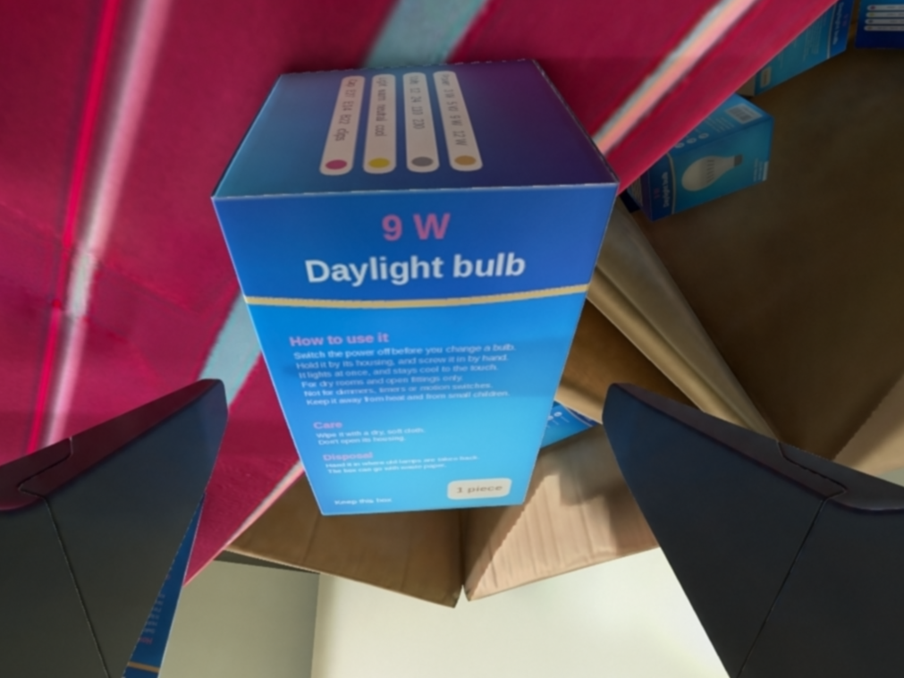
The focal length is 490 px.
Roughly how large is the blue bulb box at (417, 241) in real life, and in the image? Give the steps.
Real span ≈ 12.6 cm
Edges: (408, 66), (433, 509)
Apparent span = sqrt((433 - 408)^2 + (509 - 66)^2) = 444 px
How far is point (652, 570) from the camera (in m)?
1.157
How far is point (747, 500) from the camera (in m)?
0.074
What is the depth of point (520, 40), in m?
0.126
